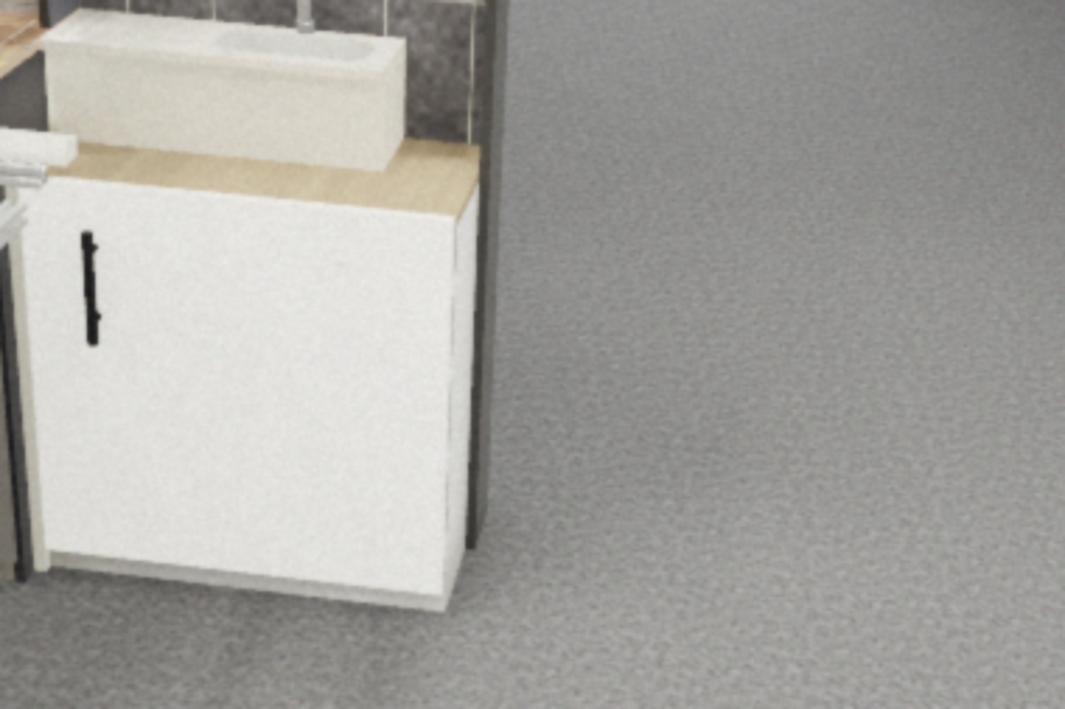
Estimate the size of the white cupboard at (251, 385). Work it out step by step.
Actual span: about 45.7 cm
Edges: (30, 364), (447, 405)
Apparent span = sqrt((447 - 30)^2 + (405 - 364)^2) = 419 px
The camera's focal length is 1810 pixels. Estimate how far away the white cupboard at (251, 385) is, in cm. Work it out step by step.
Depth = focal length * actual span / apparent span = 1810 * 45.7 / 419 = 197.4 cm
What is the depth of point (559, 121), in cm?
357.8
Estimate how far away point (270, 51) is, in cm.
199.5
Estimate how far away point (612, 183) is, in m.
3.29
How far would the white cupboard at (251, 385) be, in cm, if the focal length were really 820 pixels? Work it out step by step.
Depth = focal length * actual span / apparent span = 820 * 45.7 / 419 = 89.4 cm
